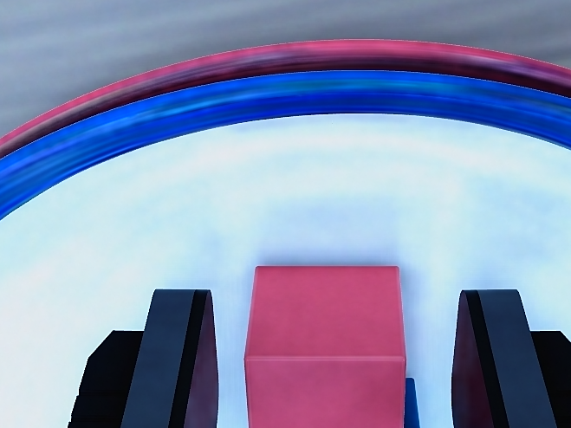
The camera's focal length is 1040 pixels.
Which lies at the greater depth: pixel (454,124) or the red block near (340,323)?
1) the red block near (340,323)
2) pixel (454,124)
1) the red block near (340,323)
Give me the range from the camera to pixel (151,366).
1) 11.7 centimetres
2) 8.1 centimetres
1) 11.7 centimetres
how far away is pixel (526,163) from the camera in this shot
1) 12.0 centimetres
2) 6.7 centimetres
1) 12.0 centimetres
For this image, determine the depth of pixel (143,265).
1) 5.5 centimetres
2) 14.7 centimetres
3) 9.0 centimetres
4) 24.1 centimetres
2) 14.7 centimetres
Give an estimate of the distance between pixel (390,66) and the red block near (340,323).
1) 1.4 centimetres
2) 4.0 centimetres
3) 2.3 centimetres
2) 4.0 centimetres
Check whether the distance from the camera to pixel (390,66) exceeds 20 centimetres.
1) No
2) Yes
1) No
